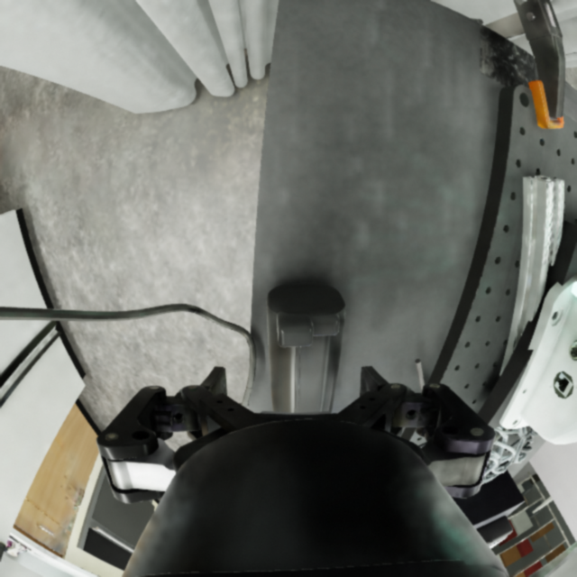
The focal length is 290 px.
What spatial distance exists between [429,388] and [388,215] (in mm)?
112

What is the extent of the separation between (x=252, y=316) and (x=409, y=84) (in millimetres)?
192

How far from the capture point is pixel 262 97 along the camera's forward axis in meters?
0.789

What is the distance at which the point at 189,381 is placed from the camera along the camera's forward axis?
49.26 inches

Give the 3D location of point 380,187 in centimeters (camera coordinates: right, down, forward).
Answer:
(5.8, -6.4, 17.4)

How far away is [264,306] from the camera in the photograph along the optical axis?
203mm

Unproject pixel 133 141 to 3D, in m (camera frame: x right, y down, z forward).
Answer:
(-0.515, -0.491, 0.801)

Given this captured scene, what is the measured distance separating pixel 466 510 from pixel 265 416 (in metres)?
0.486

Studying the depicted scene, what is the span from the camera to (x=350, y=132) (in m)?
0.158

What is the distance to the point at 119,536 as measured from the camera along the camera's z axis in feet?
3.485

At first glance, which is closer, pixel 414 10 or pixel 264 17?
pixel 414 10

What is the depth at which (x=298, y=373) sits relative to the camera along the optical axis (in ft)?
0.563

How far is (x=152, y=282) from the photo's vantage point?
1.028 m

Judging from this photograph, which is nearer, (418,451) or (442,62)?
(418,451)

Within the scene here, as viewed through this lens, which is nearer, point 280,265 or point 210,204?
point 280,265

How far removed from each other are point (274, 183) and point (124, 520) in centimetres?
202.6

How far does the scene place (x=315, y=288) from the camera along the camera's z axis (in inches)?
7.23
